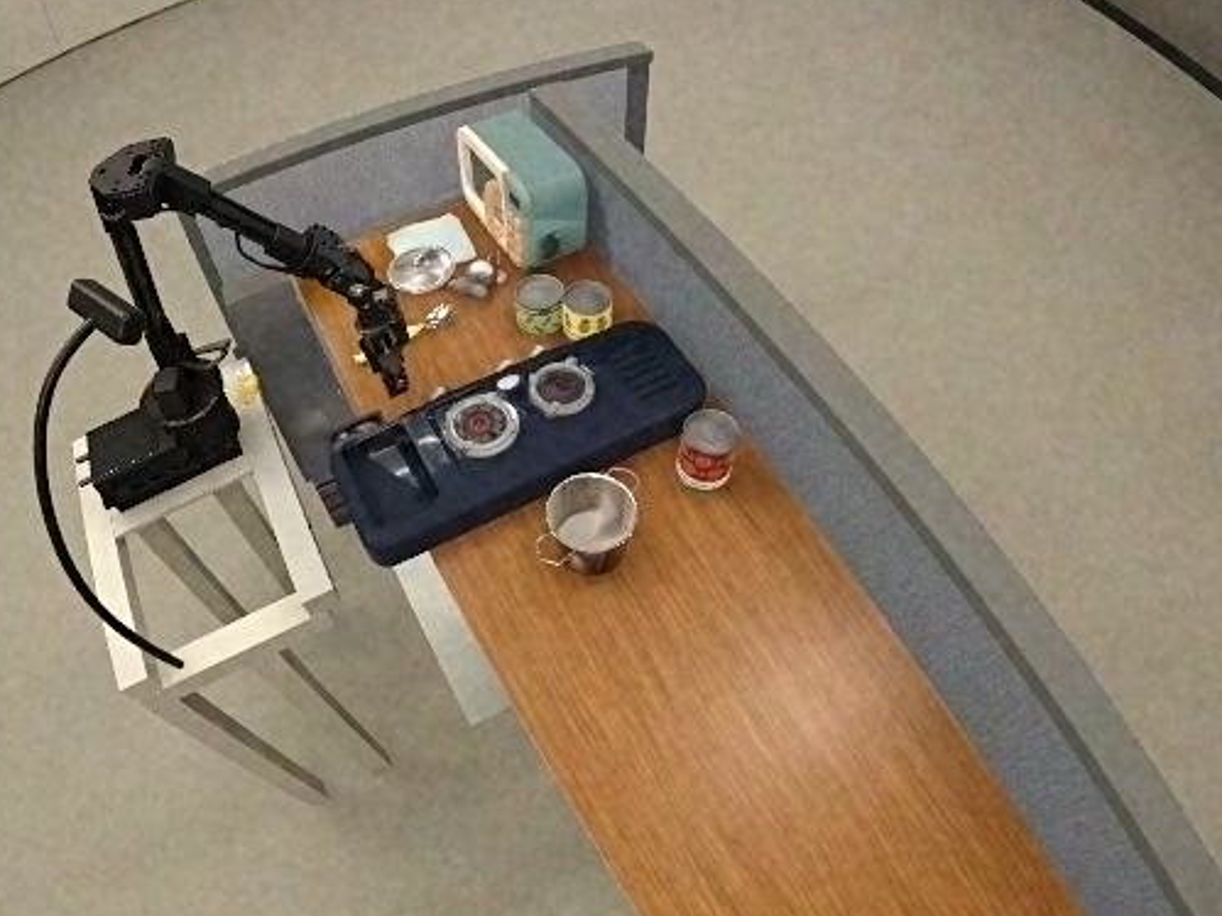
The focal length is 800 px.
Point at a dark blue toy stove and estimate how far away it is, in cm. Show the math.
Location: (437, 454)
Edges: (345, 505), (682, 352)
Size in pixels = sqrt((682 - 345)^2 + (505 - 352)^2) = 370 px
Real size ≈ 43.4 cm
Depth = focal length * real size / size in pixels = 800 * 43.4 / 370 = 93.8 cm
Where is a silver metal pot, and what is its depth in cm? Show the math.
Location: (601, 542)
Edges: (574, 572), (603, 475)
Size in pixels = sqrt((603 - 574)^2 + (572 - 475)^2) = 101 px
Real size ≈ 10.7 cm
Depth = focal length * real size / size in pixels = 800 * 10.7 / 101 = 84.8 cm
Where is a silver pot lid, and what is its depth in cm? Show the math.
Location: (434, 273)
Edges: (387, 277), (455, 260)
Size in pixels = sqrt((455 - 387)^2 + (277 - 260)^2) = 70 px
Real size ≈ 9.9 cm
Depth = focal length * real size / size in pixels = 800 * 9.9 / 70 = 113.1 cm
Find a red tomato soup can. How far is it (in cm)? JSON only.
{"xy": [708, 471], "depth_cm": 87.2}
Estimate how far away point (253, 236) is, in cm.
70.2
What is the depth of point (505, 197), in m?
1.007
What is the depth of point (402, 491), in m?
0.889
